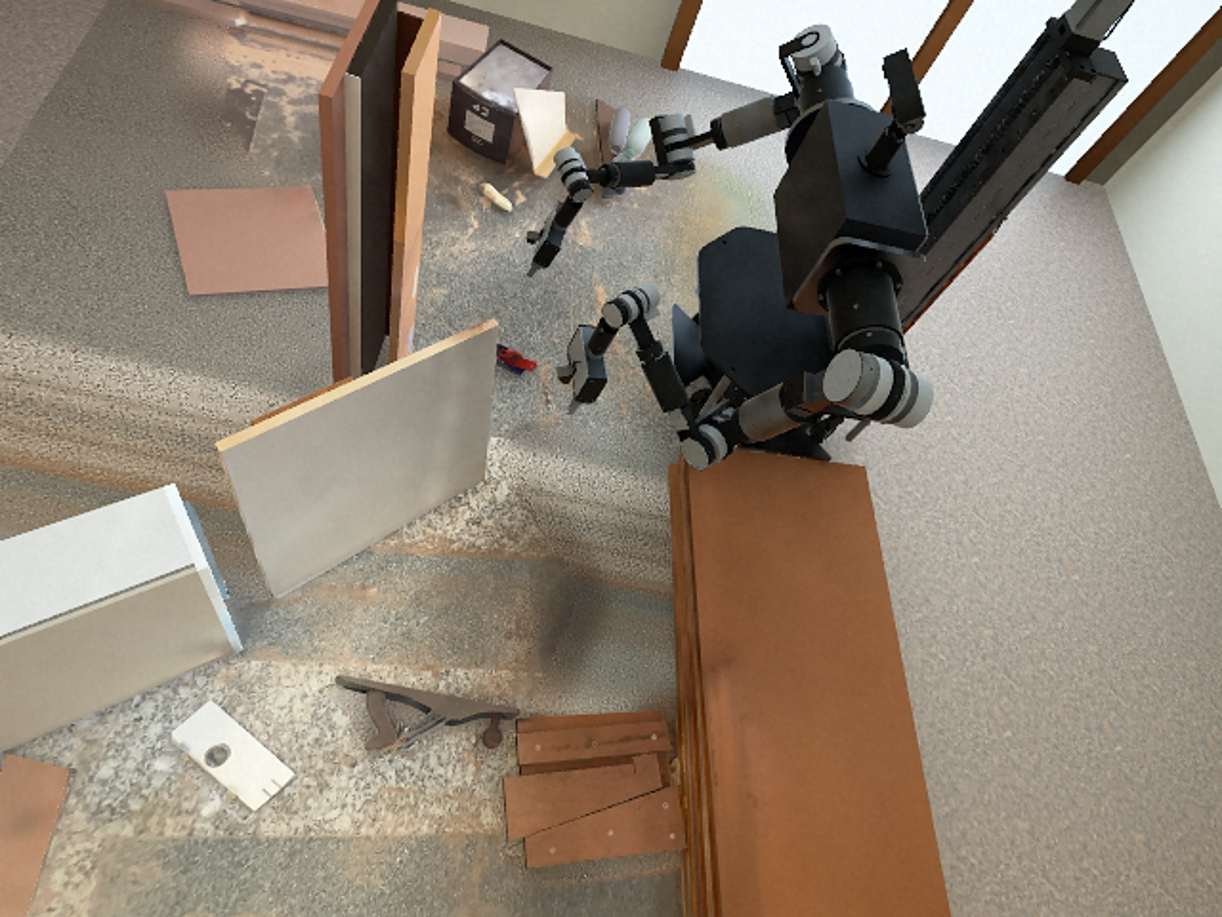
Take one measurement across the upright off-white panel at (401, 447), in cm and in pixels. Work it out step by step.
True size ~ 50.5 cm
Endpoints: (242, 520), (490, 408)
Size in the image = sqrt((490 - 242)**2 + (520 - 408)**2) = 272 px
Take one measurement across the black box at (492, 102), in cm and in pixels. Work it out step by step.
True size ~ 33.0 cm
Endpoints: (469, 148), (519, 49)
Size in the image = sqrt((519 - 469)**2 + (148 - 49)**2) = 111 px
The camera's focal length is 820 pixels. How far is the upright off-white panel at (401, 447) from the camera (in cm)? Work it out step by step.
Depth = focal length * true size / size in the image = 820 * 50.5 / 272 = 152.2 cm
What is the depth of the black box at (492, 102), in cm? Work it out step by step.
Depth = focal length * true size / size in the image = 820 * 33.0 / 111 = 243.8 cm
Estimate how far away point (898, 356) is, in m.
1.43
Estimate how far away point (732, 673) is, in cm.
166.4
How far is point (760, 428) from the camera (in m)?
1.56
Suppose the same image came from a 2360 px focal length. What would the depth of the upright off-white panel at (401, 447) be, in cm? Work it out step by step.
Depth = focal length * true size / size in the image = 2360 * 50.5 / 272 = 438.2 cm
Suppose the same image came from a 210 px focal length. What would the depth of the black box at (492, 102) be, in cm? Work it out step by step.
Depth = focal length * true size / size in the image = 210 * 33.0 / 111 = 62.4 cm
